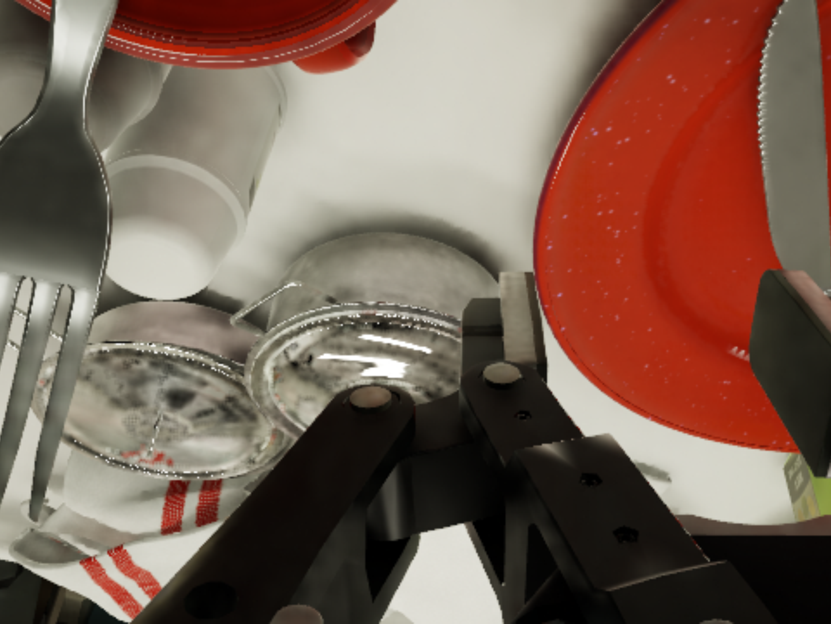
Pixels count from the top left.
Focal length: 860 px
> Determine the left-right offset of the knife at pixel x=792, y=191 from the fingertips. Write numbers in words.
Right by sixty-one millimetres
> Tell me how the hand must move, in its own frame, to be at the point at x=134, y=155. Write numbers in words.
Left by one hundred fifteen millimetres, then up by seventeen millimetres, then forward by fifty millimetres
> Align with the small steel pot at pixel x=414, y=290: left or right?
Left
> Gripper aimed at the point at x=792, y=250, within 50 millimetres? Reply YES or NO.
NO
> Say how the jaws should travel, in their own frame, to arrive at the point at x=468, y=2. Write numbers in words.
Left by thirty-four millimetres, then up by forty-seven millimetres, then forward by ninety-one millimetres
